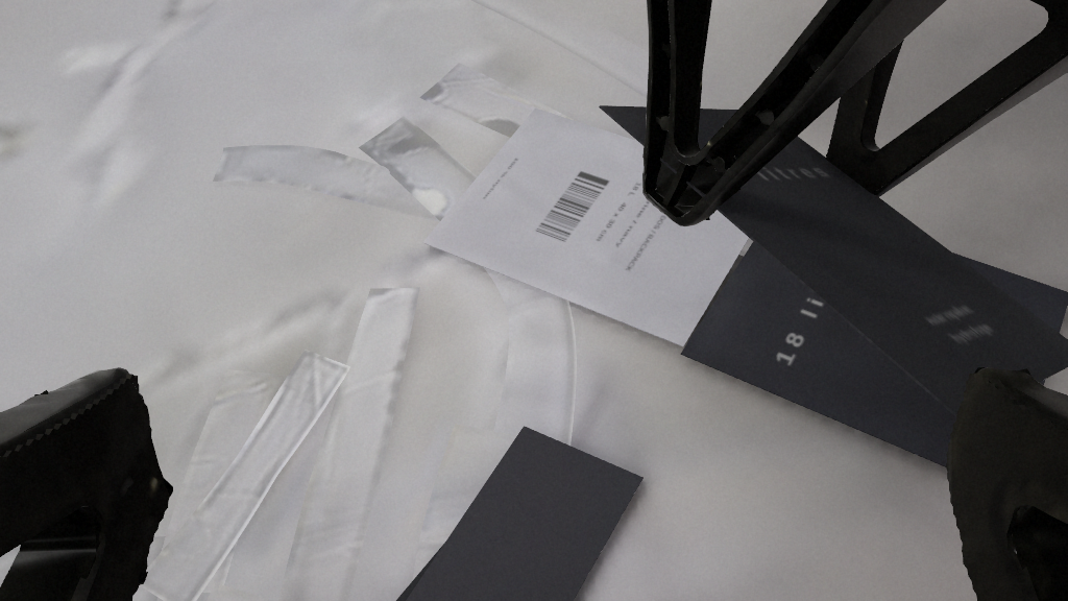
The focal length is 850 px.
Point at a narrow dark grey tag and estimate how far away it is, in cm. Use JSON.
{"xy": [516, 522], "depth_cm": 23.3}
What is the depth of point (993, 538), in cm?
8.0
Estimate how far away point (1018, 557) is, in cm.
7.7
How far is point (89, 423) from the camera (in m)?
0.075
